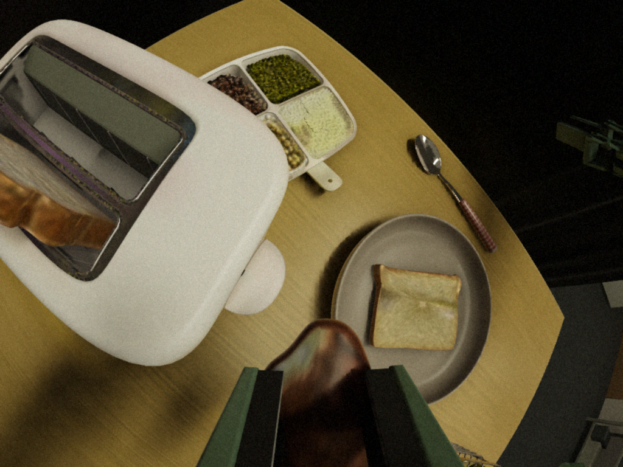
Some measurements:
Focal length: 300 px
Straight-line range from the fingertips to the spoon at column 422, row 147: thirty-five centimetres.
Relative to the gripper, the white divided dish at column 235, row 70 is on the left.
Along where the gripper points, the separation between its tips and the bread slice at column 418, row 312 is twenty centimetres.
